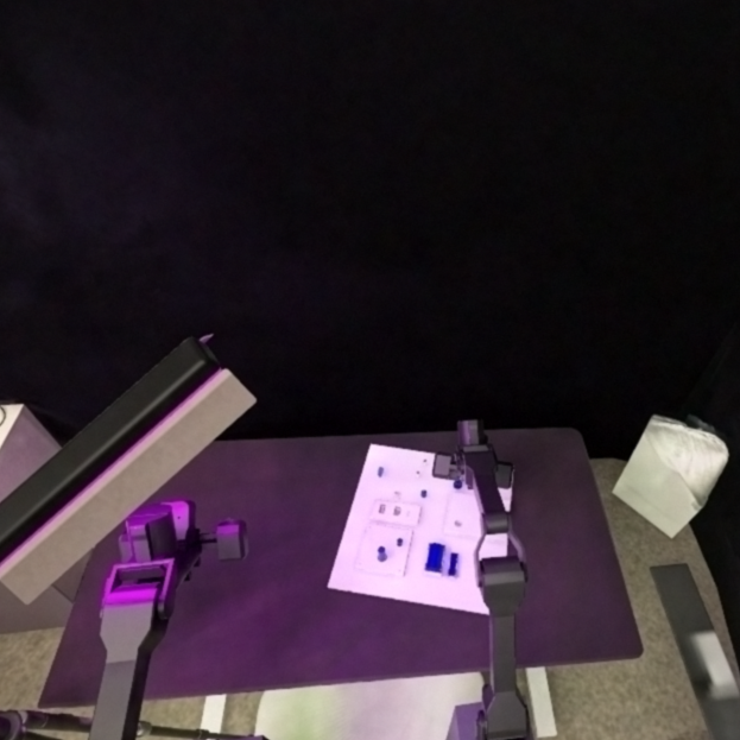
Checking the white boxy block at pixel [683, 482] against the black bar light at pixel [77, 501], the one with less depth is the black bar light.
From the viewpoint of this photo, the spot at [113, 647] is 0.69 m away.
The estimated depth of the spot at [600, 462] from the camera is 2.27 m.
The estimated distance from the white boxy block at pixel [683, 482] to the spot at [244, 656] is 1.64 m.
Measured from the camera, the farther of the spot at [379, 710] and the spot at [657, 438] is the spot at [657, 438].
